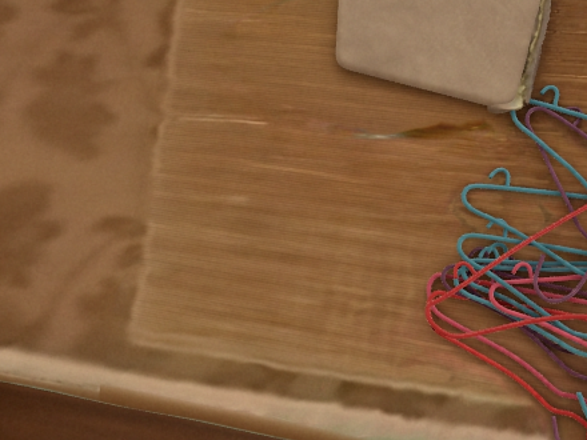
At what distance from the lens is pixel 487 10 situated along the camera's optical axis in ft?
3.47

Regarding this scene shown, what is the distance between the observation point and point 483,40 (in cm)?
105.5

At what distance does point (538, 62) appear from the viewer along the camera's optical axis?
3.445 feet

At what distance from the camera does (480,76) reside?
3.455 ft

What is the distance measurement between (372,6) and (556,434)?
0.64m

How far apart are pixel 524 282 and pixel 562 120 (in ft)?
0.76

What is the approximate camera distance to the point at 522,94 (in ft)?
3.41

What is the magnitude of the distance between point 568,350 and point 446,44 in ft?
1.48

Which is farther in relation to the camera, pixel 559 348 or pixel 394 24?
pixel 394 24

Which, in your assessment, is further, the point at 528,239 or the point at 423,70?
the point at 423,70

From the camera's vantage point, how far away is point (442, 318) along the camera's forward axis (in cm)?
102.7

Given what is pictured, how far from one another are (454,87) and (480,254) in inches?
9.45

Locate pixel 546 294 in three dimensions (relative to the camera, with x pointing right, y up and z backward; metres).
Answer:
(0.337, -0.098, -1.004)

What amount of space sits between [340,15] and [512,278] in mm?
455

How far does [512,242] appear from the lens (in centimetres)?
100.9

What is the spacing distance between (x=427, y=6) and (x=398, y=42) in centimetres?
6.6

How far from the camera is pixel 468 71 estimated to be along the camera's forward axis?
41.65 inches

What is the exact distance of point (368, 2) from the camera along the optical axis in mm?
1095

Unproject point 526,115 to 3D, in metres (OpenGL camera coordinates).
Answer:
(0.325, 0.147, -1.043)

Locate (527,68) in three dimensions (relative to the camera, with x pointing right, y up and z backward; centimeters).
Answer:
(32.7, 21.2, -104.1)
